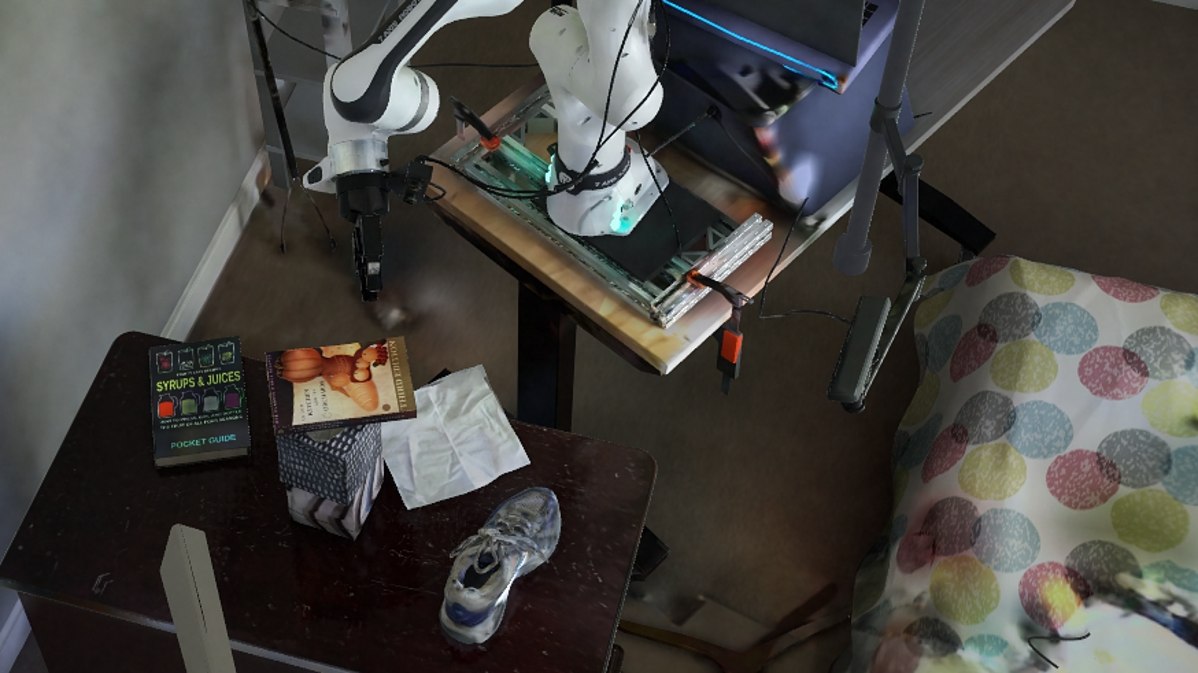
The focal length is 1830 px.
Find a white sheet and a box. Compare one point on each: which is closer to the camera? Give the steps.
White sheet: pixel (424, 472), depth ≈ 286.2 cm
Box: pixel (347, 451), depth ≈ 258.1 cm
Comparison: 258.1 < 286.2
Answer: box
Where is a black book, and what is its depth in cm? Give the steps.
Position in the image: (206, 388)
Edges: (152, 406), (245, 397)
Size in the image = √((245 − 152)² + (406 − 397)²) = 93 px
Actual size ≈ 14.7 cm
Distance from the camera = focal length × actual size / size in the image = 1830 × 14.7 / 93 = 289.3 cm
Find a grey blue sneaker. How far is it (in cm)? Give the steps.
Position in the image: (527, 527)
Edges: (444, 629), (550, 490)
Size in the image = √((550 − 444)² + (629 − 490)²) = 175 px
Actual size ≈ 27.0 cm
Distance from the camera = focal length × actual size / size in the image = 1830 × 27.0 / 175 = 282.3 cm
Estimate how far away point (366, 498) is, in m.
2.760
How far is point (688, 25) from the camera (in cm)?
316.0
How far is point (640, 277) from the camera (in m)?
3.028
